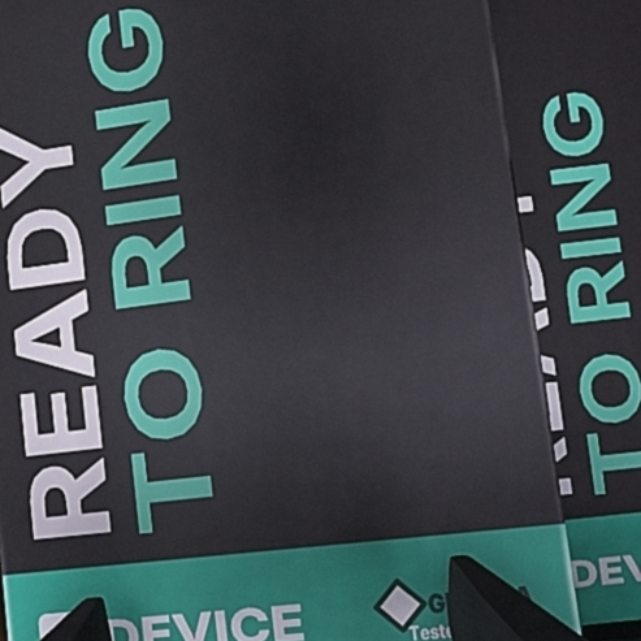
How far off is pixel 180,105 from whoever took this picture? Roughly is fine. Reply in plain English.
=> Pixel 180,105 sits 13 centimeters from the camera.
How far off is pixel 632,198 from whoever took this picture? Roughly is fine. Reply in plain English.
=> Pixel 632,198 sits 17 centimeters from the camera.
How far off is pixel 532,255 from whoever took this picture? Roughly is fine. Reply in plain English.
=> Pixel 532,255 sits 17 centimeters from the camera.
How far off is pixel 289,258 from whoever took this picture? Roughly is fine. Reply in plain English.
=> Pixel 289,258 sits 12 centimeters from the camera.
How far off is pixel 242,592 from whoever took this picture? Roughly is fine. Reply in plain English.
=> Pixel 242,592 sits 12 centimeters from the camera.
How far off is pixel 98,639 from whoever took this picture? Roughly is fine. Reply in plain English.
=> Pixel 98,639 sits 10 centimeters from the camera.
